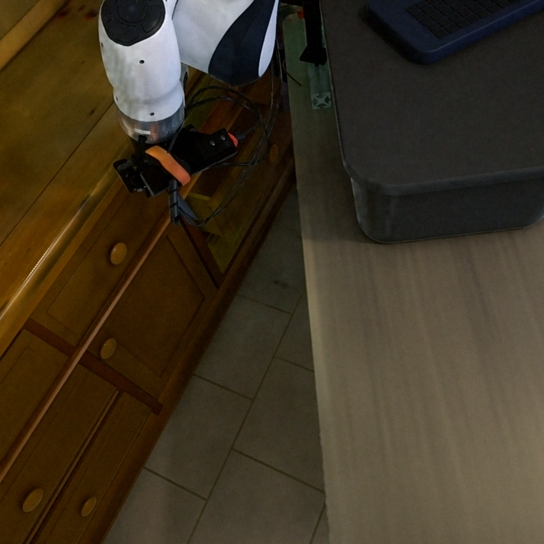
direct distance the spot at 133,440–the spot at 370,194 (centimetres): 98.8
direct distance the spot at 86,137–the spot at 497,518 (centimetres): 87.4
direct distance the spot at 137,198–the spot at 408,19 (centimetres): 60.0
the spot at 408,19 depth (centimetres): 77.5
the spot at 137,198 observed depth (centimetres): 101.3
